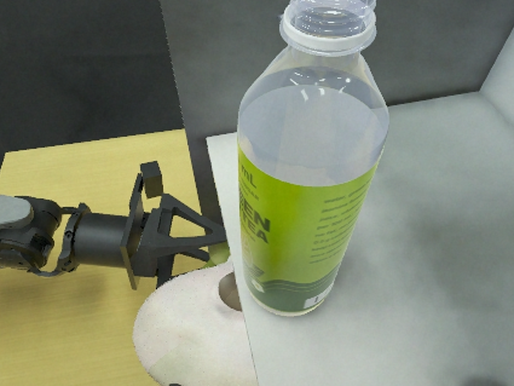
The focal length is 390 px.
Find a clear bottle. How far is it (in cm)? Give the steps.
Pixel: (295, 173)
Endpoints: (239, 111), (378, 163)
Size in pixels = √((378 - 239)² + (163 - 111)²) = 148 px
Real size ≈ 5.7 cm
Depth = focal length · real size / size in pixels = 390 · 5.7 / 148 = 15.0 cm
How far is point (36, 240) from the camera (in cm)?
40.9
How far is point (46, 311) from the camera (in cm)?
59.1
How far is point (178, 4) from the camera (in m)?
0.26
